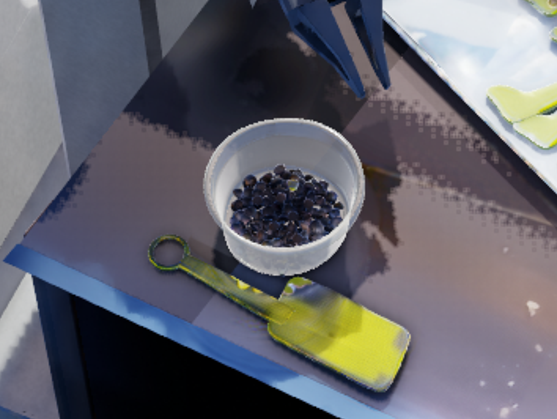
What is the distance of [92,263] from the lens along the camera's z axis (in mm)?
3312

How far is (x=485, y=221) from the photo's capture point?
10.871 ft

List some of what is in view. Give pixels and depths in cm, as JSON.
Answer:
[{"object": "translucent round cup", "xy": [337, 158], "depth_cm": 330.6}, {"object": "silver metal tray", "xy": [460, 35], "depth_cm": 339.3}, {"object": "yellow spatula", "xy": [315, 314], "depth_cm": 327.3}]

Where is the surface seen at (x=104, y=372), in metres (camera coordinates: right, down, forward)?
(-0.134, 0.125, 3.456)

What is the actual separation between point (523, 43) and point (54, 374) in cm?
45.7

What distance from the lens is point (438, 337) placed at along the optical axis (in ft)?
10.717

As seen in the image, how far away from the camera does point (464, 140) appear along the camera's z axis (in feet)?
10.987

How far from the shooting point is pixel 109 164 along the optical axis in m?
3.354

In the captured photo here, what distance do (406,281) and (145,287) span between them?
19.2 centimetres

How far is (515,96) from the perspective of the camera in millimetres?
3355

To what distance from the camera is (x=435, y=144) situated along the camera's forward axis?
3349 mm

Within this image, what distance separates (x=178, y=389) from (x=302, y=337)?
0.179m

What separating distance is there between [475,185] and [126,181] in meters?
0.260

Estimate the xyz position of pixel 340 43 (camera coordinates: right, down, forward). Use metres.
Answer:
(0.045, -0.119, 3.222)

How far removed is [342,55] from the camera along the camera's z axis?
10.577 ft
